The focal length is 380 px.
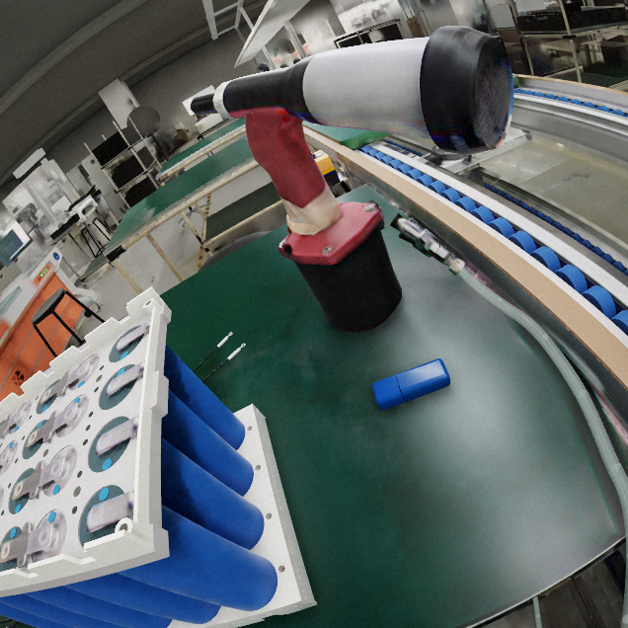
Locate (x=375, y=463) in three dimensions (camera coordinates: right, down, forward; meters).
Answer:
(0.045, 0.107, 0.255)

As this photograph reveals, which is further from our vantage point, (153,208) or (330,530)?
(153,208)

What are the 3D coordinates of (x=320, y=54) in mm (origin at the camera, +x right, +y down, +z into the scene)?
(5, -151, 185)

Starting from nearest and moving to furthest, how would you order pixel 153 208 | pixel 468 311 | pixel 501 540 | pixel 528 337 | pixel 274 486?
1. pixel 501 540
2. pixel 274 486
3. pixel 528 337
4. pixel 468 311
5. pixel 153 208

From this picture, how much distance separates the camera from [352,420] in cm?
29.2

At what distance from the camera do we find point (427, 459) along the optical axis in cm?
24.0

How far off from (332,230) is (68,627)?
0.386 m

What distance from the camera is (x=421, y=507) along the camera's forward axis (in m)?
0.216

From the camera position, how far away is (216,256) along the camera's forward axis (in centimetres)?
120.7

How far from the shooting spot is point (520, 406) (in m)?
0.235

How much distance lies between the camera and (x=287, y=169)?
0.282 metres

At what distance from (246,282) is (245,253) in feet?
0.319

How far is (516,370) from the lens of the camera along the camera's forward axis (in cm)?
25.7

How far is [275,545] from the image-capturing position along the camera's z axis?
21.1 cm

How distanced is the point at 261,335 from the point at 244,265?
0.190 meters

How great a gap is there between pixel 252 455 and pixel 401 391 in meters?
0.124

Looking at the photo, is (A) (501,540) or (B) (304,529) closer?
(A) (501,540)

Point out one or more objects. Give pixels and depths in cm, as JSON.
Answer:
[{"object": "battery module", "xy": [114, 551], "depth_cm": 10.1}, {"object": "blue rounded block", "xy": [422, 383], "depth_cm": 27.1}, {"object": "quick coupler", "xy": [423, 240], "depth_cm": 32.2}, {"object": "pale air hose", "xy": [620, 485], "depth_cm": 14.7}]
